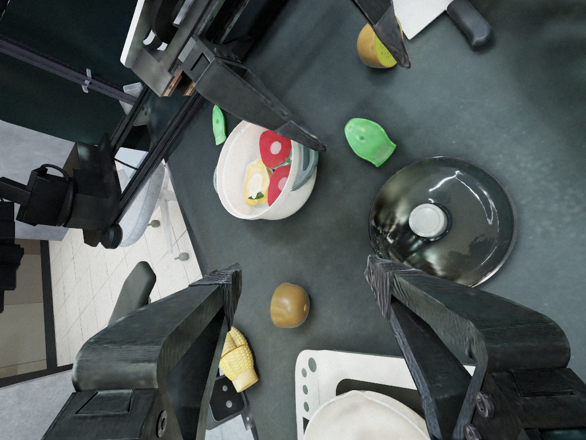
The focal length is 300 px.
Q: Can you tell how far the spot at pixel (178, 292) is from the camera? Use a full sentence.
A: The z-distance from the camera to the spot at pixel (178, 292) is 10.8 cm.
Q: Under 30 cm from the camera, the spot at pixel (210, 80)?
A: yep
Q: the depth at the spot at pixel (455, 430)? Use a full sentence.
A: From the viewpoint of this photo, the spot at pixel (455, 430) is 8.4 cm away.
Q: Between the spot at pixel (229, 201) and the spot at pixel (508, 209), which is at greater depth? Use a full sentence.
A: Comparing how far the spot at pixel (229, 201) and the spot at pixel (508, 209) are from the camera, the farther is the spot at pixel (229, 201).
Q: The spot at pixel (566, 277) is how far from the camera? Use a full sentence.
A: Looking through the camera, the spot at pixel (566, 277) is about 20.6 cm away.
